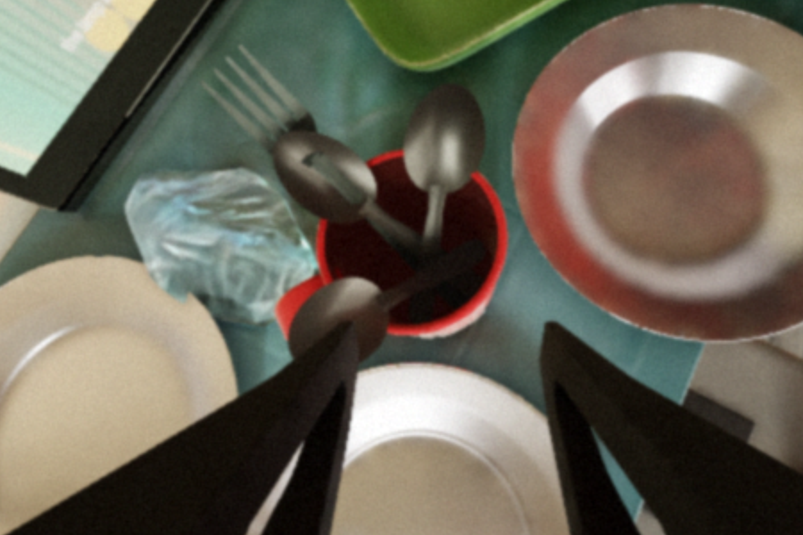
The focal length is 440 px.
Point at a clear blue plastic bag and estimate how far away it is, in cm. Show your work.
Position in the image: (200, 252)
Endpoints: (167, 292), (267, 183)
Span in the image = √((267 - 167)² + (292 - 183)²) = 148 px
Real span ≈ 9.2 cm
Distance from the camera = focal length · real span / span in the image = 440 · 9.2 / 148 = 27.4 cm
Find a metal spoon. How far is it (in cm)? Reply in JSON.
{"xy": [350, 293], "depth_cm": 17.9}
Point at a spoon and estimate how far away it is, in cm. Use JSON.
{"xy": [429, 159], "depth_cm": 19.8}
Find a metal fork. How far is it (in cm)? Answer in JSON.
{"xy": [273, 107], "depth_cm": 17.5}
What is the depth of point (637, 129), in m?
0.290
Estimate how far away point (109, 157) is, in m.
0.313
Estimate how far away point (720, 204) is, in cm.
27.5
